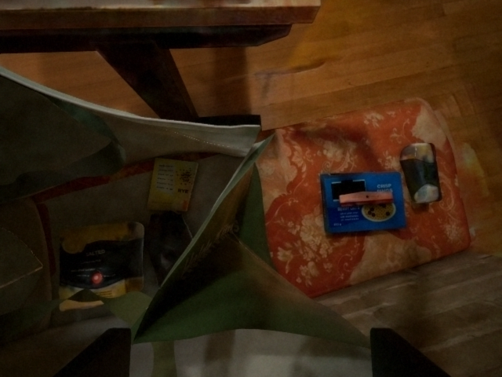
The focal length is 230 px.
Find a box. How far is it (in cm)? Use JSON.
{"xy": [357, 181], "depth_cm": 55.3}
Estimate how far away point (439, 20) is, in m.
1.122
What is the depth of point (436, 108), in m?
1.091
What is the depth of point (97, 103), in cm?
95.5
